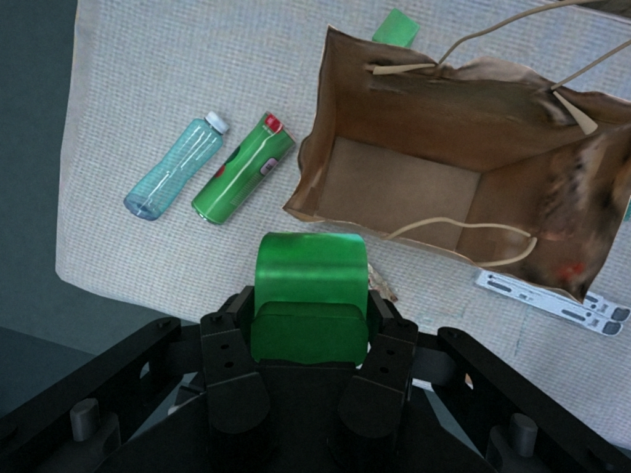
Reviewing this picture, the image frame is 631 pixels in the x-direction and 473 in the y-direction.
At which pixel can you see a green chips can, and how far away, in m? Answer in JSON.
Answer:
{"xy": [210, 201], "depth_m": 0.432}

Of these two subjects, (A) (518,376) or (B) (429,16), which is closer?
(A) (518,376)

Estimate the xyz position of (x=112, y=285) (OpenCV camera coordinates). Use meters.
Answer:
(-0.429, 0.103, 0.538)

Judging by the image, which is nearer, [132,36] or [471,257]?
[471,257]

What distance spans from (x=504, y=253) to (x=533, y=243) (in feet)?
0.520

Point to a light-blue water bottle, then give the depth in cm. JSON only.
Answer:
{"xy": [171, 182], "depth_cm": 44.8}

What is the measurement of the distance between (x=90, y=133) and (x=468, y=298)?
0.802 metres

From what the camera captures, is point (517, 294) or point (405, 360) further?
point (517, 294)

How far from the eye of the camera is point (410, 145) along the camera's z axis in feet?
1.395

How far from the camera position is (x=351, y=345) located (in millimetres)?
126

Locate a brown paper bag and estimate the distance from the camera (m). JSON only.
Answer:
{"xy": [520, 179], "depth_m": 0.365}

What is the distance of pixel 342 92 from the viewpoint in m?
0.305

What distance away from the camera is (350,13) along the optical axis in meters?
0.440

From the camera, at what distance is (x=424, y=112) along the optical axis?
31.0 cm

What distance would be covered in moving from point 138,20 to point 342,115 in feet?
1.409

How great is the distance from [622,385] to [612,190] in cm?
53.7

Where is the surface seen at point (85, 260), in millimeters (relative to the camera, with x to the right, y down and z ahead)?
(-482, 50, 534)

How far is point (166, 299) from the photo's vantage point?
535 mm

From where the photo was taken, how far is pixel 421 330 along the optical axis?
51.0 centimetres

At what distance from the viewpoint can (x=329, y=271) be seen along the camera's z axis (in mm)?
139
